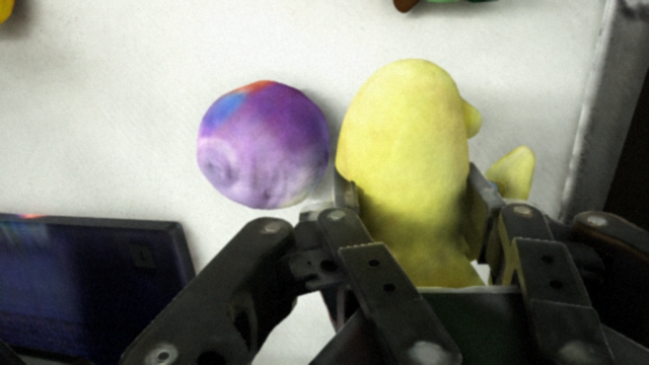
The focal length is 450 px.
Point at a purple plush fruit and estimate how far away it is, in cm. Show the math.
Location: (258, 137)
Opposite edges: (202, 119), (325, 169)
Apparent size = sqrt((325 - 202)^2 + (169 - 119)^2) = 133 px
True size: about 6.4 cm
Distance from the camera = focal length * true size / apparent size = 450 * 6.4 / 133 = 21.7 cm
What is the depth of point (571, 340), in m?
0.080
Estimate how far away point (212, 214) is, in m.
0.310
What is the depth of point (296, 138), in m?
0.208
